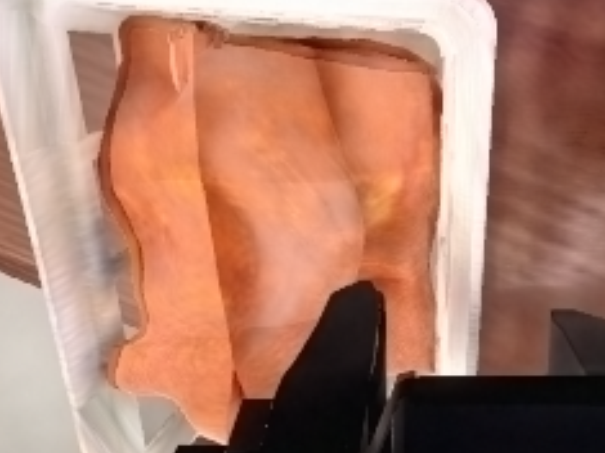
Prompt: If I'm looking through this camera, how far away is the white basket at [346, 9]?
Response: Depth: 5.0 in.

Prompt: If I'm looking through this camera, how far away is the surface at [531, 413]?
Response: Depth: 2.8 in.

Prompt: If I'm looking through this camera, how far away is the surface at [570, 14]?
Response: Depth: 6.4 in.

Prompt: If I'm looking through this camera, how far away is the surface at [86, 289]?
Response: Depth: 7.2 in.

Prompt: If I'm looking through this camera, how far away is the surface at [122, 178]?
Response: Depth: 6.8 in.

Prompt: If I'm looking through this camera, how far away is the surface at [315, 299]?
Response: Depth: 7.0 in.

